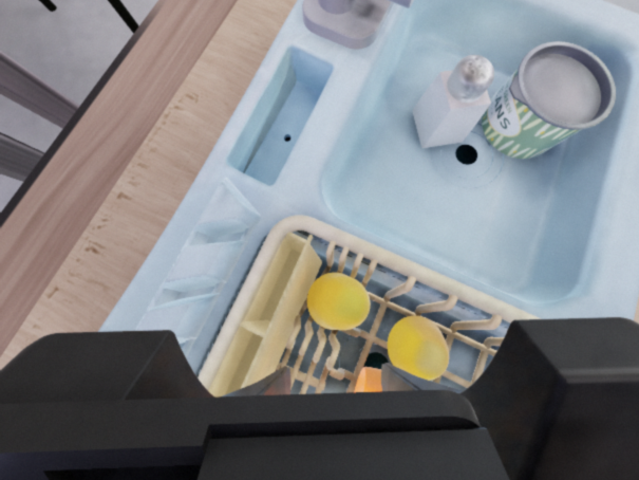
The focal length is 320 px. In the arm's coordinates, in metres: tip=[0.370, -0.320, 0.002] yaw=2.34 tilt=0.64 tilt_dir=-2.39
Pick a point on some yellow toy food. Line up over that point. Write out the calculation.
Yellow toy food: pixel (327, 293)
Spot straight below the gripper: (334, 358)
Gap right in the picture ≈ -0.003 m
Gap up in the picture ≈ 0.035 m
Picture right, in the arm's axes = (cos(yaw), sin(yaw)) = (cos(2.34), sin(2.34)) = (-0.696, 0.718)
Picture up, in the arm's axes = (-sin(yaw), cos(yaw)) = (-0.718, -0.696)
Move = gap right × picture right + gap up × picture up = -0.003 × (-0.696, 0.718) + 0.035 × (-0.718, -0.696) = (-0.023, -0.027) m
Target = tip + move = (0.370, -0.320) + (-0.023, -0.027) = (0.347, -0.347) m
Length of the move = √((-0.023)² + (-0.027)²) = 0.035 m
Already lined up (within 0.02 m)? 0.035 ≥ 0.02, so no
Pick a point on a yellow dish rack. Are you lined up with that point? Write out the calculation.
Yellow dish rack: pixel (276, 322)
Spot straight below the gripper: (334, 358)
Gap right in the picture ≈ -0.031 m
Gap up in the picture ≈ 0.020 m
Picture right, in the arm's axes = (cos(yaw), sin(yaw)) = (cos(2.34), sin(2.34)) = (-0.696, 0.718)
Picture up, in the arm's axes = (-sin(yaw), cos(yaw)) = (-0.718, -0.696)
Move = gap right × picture right + gap up × picture up = -0.031 × (-0.696, 0.718) + 0.020 × (-0.718, -0.696) = (0.007, -0.036) m
Target = tip + move = (0.370, -0.320) + (0.007, -0.036) = (0.377, -0.356) m
Length of the move = √(0.007² + (-0.036)²) = 0.037 m
Lined up (within 0.02 m)? 0.037 ≥ 0.02, so no
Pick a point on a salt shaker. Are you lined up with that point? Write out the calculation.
Salt shaker: pixel (450, 100)
Spot straight below the gripper: (334, 358)
Gap right in the picture ≈ 0.078 m
Gap up in the picture ≈ 0.153 m
Picture right, in the arm's axes = (cos(yaw), sin(yaw)) = (cos(2.34), sin(2.34)) = (-0.696, 0.718)
Picture up, in the arm's axes = (-sin(yaw), cos(yaw)) = (-0.718, -0.696)
Move = gap right × picture right + gap up × picture up = 0.078 × (-0.696, 0.718) + 0.153 × (-0.718, -0.696) = (-0.164, -0.050) m
Target = tip + move = (0.370, -0.320) + (-0.164, -0.050) = (0.206, -0.370) m
Length of the move = √((-0.164)² + (-0.050)²) = 0.171 m
Lined up (within 0.02 m)? 0.171 ≥ 0.02, so no
